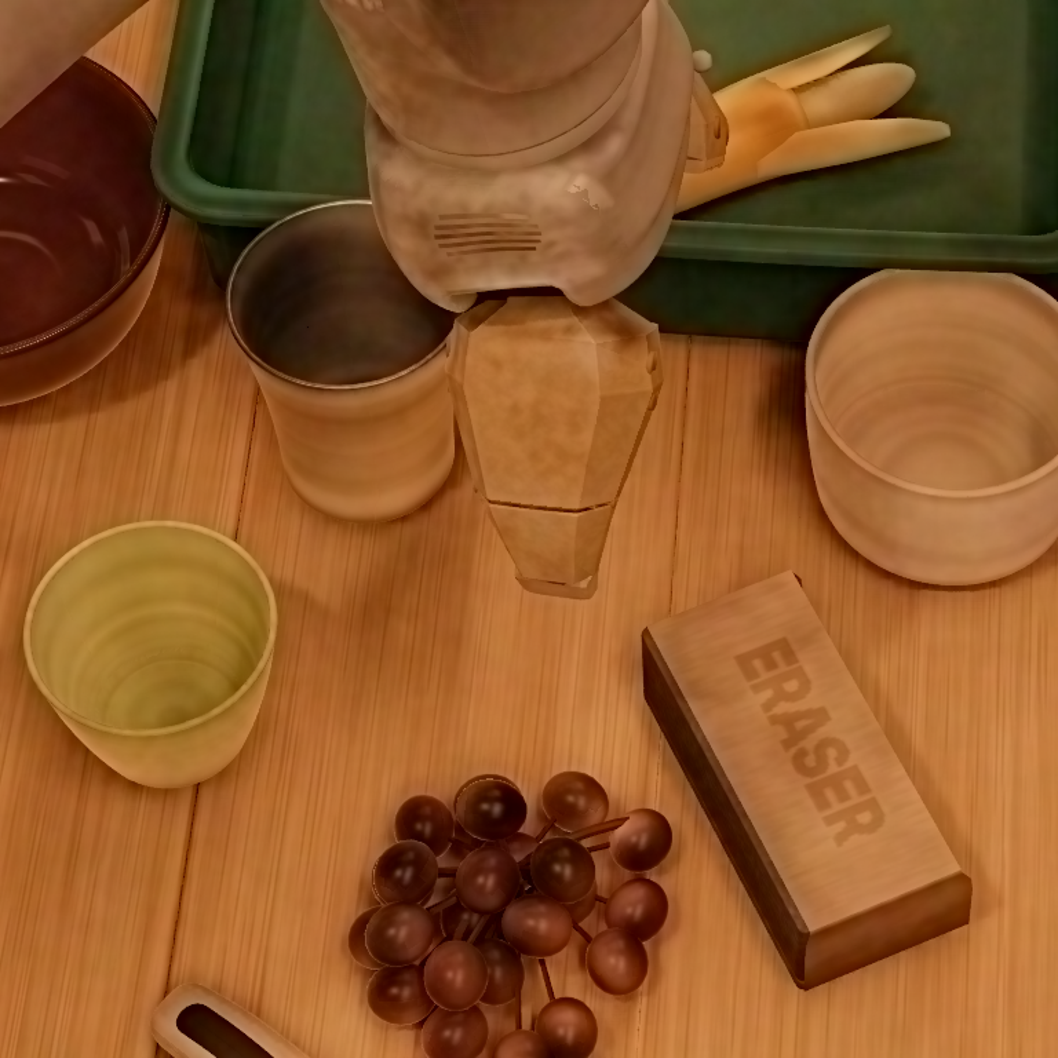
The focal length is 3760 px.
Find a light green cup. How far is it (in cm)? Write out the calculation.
Location: (120, 639)
Endpoints: (68, 551), (249, 731)
Size in pixels = √((249 - 68)² + (731 - 551)²) = 255 px
Physical size ≈ 8.3 cm
Distance = focal length · physical size / size in pixels = 3760 · 8.3 / 255 = 122.4 cm
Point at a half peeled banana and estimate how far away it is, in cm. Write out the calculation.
Location: (791, 134)
Endpoints: (782, 64), (811, 169)
Size in pixels = √((811 - 782)² + (169 - 64)²) = 109 px
Physical size ≈ 4.0 cm
Distance = focal length · physical size / size in pixels = 3760 · 4.0 / 109 = 138.0 cm
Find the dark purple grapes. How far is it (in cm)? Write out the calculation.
Location: (485, 812)
Endpoints: (359, 914), (668, 914)
Size in pixels = 668 - 359 = 309 px
Physical size ≈ 9.8 cm
Distance = focal length · physical size / size in pixels = 3760 · 9.8 / 309 = 119.2 cm
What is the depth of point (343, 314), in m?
1.297
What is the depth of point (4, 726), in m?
1.264
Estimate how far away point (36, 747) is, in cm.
125.9
